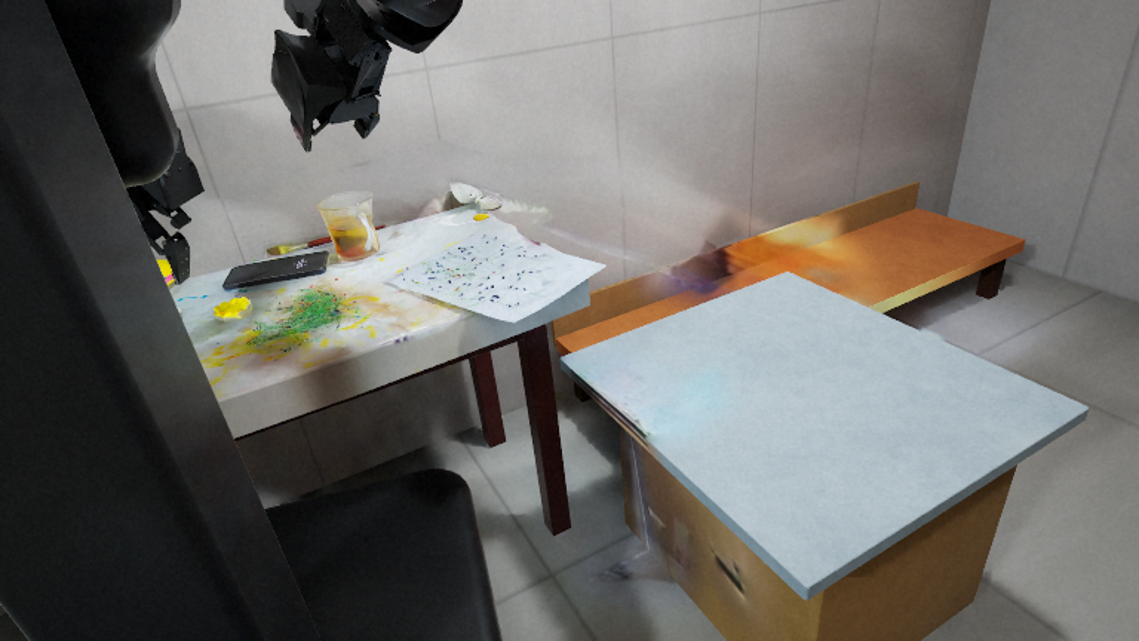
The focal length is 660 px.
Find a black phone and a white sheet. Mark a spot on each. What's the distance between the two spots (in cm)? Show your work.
Black phone: pixel (319, 263), depth ≈ 111.0 cm
White sheet: pixel (450, 273), depth ≈ 104.1 cm
Gap in the image plane ≈ 23.4 cm
Depth gap = 111.0 - 104.1 = 6.9 cm
Straight-line distance = √(gap in the image plane² + depth gap²) = √(23.4² + 6.9²) = 24.4 cm
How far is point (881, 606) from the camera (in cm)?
87.6
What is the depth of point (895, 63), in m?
1.77
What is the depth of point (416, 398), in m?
1.46
